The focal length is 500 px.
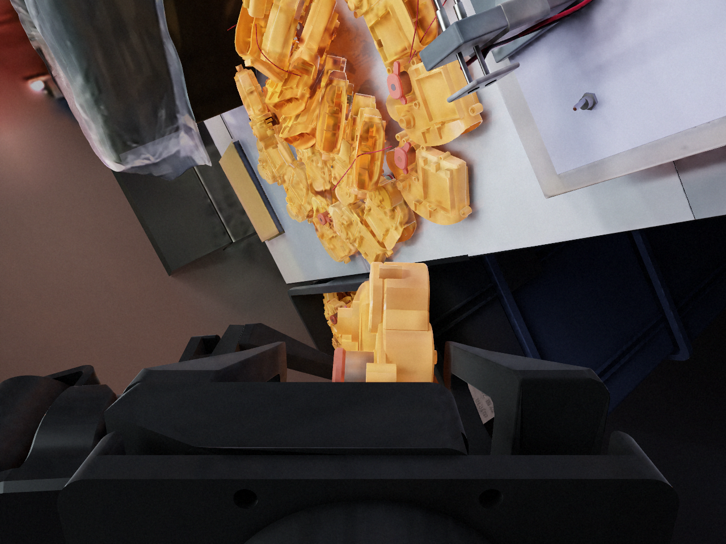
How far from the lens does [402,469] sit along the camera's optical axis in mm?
83

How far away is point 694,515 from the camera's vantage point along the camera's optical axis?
1484 mm

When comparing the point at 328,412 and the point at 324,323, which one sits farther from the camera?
the point at 324,323

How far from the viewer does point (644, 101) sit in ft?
0.76

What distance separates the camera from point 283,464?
0.08 metres

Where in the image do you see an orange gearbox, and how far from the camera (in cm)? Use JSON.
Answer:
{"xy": [389, 312], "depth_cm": 17.4}

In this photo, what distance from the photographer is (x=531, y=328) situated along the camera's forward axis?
2.486 ft

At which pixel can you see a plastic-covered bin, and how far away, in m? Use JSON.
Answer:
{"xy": [122, 84], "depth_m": 0.600}

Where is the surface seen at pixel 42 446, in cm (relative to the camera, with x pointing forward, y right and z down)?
(20.7, -13.2, 7.2)

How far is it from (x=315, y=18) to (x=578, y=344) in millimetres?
620

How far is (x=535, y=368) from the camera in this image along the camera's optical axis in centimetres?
11.4

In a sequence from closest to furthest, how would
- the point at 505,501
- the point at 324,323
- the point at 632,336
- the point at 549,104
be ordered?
the point at 505,501 → the point at 549,104 → the point at 632,336 → the point at 324,323

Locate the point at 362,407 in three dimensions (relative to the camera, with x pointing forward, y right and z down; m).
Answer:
(0.100, 0.000, 0.027)

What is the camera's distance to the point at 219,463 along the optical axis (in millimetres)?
84

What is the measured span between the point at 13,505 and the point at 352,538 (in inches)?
7.48

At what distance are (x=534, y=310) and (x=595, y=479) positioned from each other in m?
0.72

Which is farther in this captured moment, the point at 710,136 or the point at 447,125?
the point at 447,125

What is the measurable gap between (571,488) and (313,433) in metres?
0.04

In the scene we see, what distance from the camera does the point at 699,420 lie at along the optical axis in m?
1.31
